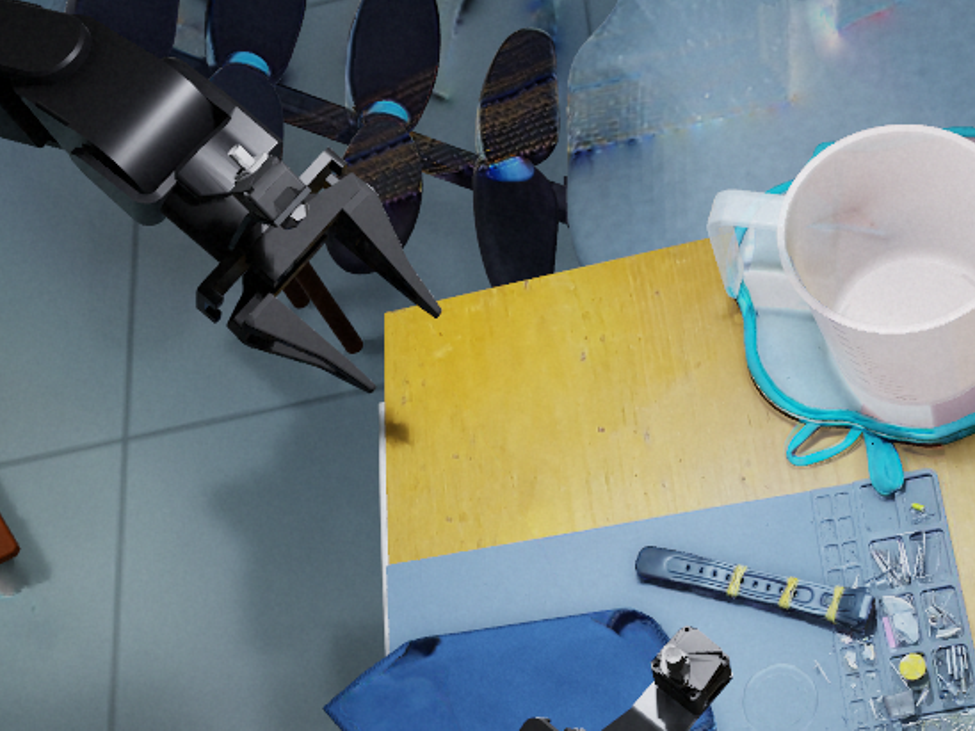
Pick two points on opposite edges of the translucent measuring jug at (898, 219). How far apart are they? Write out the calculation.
Actual span ≈ 12.8 cm
Edges: (819, 329), (959, 135)
Span in the image = √((959 − 819)² + (329 − 135)²) = 239 px
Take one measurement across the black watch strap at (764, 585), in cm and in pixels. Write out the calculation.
Actual span ≈ 13.6 cm
Edges: (639, 553), (873, 613)
Span in the image = √((873 − 639)² + (613 − 553)²) = 242 px
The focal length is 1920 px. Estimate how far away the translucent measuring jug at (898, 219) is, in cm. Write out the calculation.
Distance = focal length × actual span ÷ span in the image = 1920 × 12.8 ÷ 239 = 102.8 cm
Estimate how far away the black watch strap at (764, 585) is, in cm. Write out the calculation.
Distance = focal length × actual span ÷ span in the image = 1920 × 13.6 ÷ 242 = 107.9 cm
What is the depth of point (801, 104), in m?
1.725
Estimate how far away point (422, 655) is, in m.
1.057
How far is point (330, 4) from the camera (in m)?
2.540
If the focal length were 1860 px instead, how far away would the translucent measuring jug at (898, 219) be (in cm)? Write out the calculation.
Distance = focal length × actual span ÷ span in the image = 1860 × 12.8 ÷ 239 = 99.6 cm
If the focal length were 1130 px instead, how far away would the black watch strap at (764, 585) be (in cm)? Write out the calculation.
Distance = focal length × actual span ÷ span in the image = 1130 × 13.6 ÷ 242 = 63.5 cm
